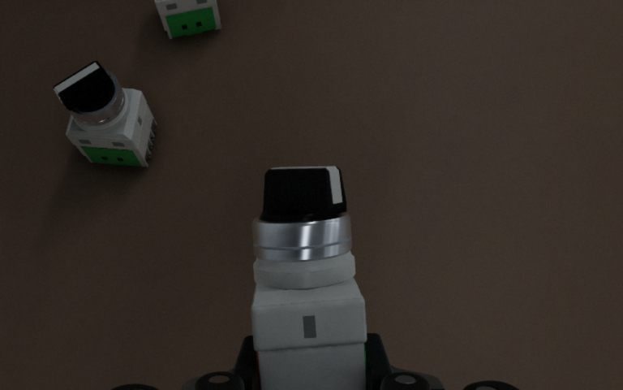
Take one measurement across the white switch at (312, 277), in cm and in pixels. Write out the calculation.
True size: about 2.8 cm
Endpoints: (254, 279), (353, 277)
Apparent size = sqrt((353 - 254)^2 + (279 - 277)^2) = 99 px
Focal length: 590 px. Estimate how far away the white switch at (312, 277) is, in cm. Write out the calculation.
Distance from the camera = focal length * true size / apparent size = 590 * 2.8 / 99 = 16.7 cm
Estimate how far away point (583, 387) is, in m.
0.298
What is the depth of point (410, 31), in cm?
37.8
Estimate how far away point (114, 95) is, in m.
0.291
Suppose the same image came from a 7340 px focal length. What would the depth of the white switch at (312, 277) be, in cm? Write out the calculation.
Distance from the camera = focal length * true size / apparent size = 7340 * 2.8 / 99 = 207.6 cm
